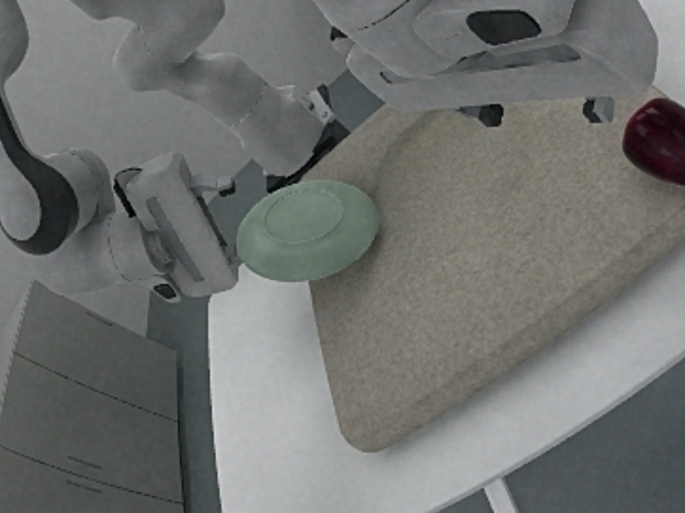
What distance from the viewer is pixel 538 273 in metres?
0.429

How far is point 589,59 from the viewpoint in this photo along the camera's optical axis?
21.8 cm

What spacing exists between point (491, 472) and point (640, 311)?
0.200 metres

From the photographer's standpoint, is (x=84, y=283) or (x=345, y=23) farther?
(x=84, y=283)

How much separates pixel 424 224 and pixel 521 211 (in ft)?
0.396

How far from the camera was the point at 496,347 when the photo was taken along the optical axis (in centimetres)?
43.4

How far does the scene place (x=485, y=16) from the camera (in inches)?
7.68

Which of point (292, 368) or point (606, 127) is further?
point (292, 368)

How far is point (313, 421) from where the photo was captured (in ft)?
2.056

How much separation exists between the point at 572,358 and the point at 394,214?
27.2 centimetres

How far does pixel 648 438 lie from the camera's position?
3.014ft

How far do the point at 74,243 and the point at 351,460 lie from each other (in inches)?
16.16

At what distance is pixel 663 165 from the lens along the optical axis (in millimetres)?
335

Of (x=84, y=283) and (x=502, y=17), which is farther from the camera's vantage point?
(x=84, y=283)

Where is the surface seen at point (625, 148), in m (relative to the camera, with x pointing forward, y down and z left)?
(0.364, -0.086, -0.228)

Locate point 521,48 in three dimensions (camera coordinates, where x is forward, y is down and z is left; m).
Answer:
(0.217, -0.099, -0.082)

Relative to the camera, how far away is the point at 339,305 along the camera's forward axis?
0.603 m
